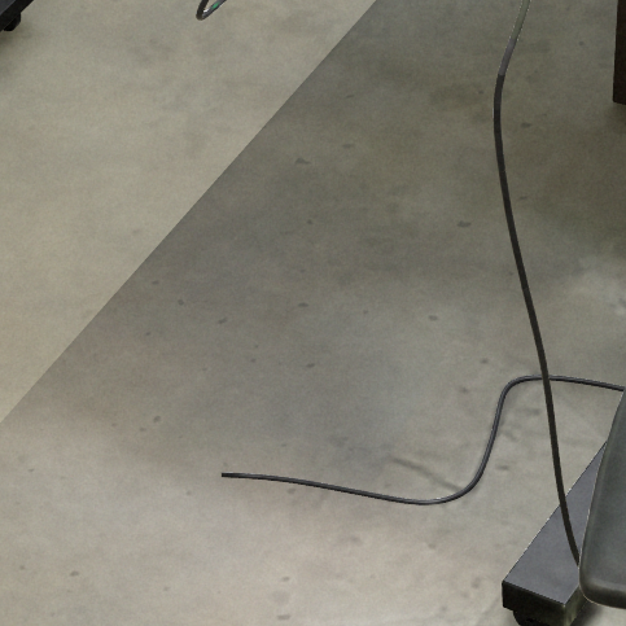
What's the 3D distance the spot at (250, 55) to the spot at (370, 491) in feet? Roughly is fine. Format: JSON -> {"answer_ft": 2}
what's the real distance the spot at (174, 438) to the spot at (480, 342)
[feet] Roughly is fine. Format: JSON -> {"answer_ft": 1}
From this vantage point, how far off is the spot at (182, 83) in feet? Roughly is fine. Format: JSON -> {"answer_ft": 14}
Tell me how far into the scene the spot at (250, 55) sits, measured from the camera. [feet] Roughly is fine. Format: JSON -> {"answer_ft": 14}
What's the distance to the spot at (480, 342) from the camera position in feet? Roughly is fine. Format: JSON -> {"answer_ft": 12}
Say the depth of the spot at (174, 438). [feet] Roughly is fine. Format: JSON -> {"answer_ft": 12}
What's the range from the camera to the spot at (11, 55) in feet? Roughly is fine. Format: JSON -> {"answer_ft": 14}
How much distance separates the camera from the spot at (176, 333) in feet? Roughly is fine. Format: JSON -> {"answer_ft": 13}
